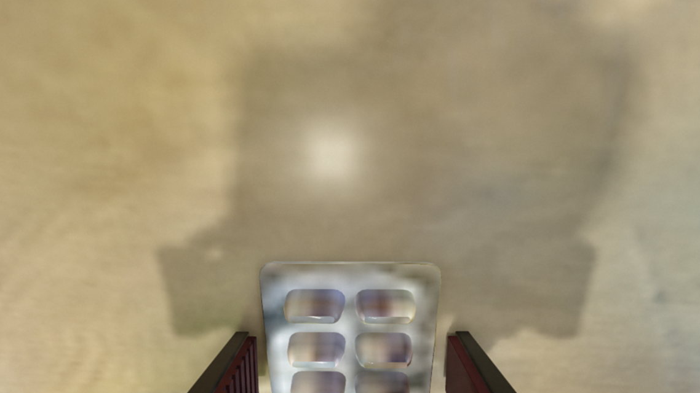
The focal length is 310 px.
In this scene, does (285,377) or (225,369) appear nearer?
(225,369)

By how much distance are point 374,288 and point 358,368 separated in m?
0.03

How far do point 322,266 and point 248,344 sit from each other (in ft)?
0.12

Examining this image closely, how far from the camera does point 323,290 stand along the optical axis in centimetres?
9.9

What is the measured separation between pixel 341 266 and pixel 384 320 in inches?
0.81

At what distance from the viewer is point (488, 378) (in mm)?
82

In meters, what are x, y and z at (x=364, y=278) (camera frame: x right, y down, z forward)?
(0.005, 0.027, 0.098)

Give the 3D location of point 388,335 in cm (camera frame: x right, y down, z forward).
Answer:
(1.3, 4.7, 10.3)

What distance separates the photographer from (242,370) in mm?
91

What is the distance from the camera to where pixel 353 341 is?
10.5 centimetres

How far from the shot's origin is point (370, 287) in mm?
99

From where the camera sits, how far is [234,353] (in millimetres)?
94

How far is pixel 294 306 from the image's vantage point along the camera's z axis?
9.3cm

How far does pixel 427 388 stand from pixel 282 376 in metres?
0.05

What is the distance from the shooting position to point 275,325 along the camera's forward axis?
10.4 cm

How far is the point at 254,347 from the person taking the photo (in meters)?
0.10

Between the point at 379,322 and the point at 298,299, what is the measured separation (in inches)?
1.01

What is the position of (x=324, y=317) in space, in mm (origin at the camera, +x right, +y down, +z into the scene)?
(-8, 37, 91)
